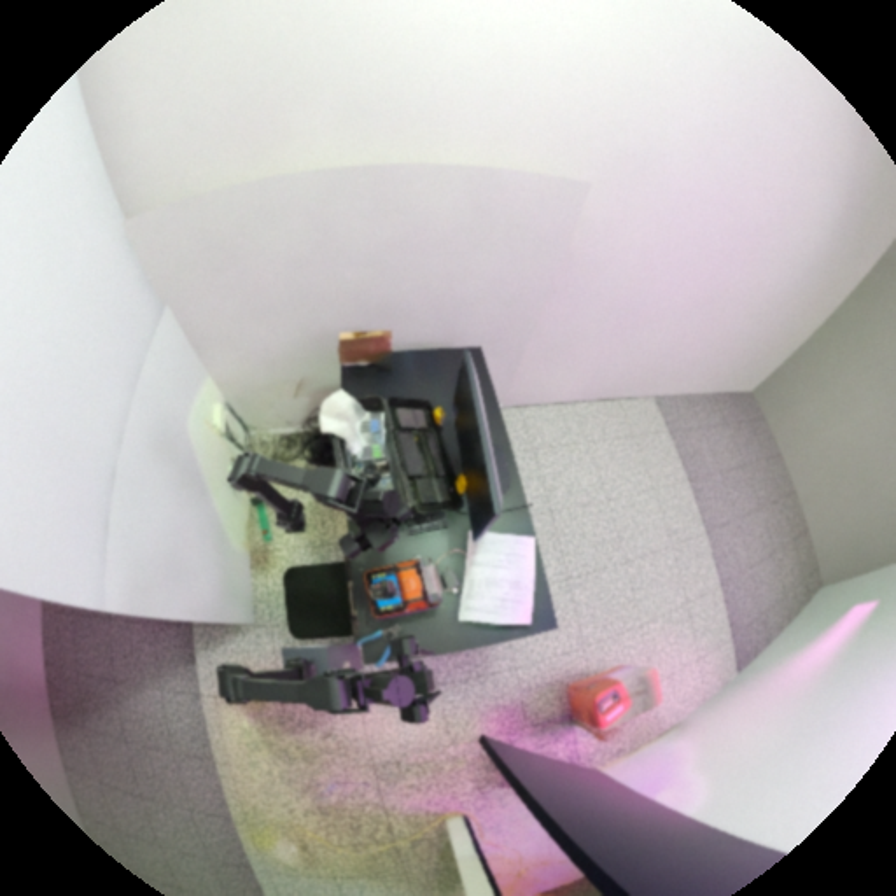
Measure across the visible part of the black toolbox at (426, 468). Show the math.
Actual span ≈ 40.9 cm
Edges: (395, 397), (444, 510)
Apparent span = √((444 − 395)² + (510 − 397)²) = 123 px
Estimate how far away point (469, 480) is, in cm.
106.7
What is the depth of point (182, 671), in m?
1.36
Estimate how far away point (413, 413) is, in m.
1.22
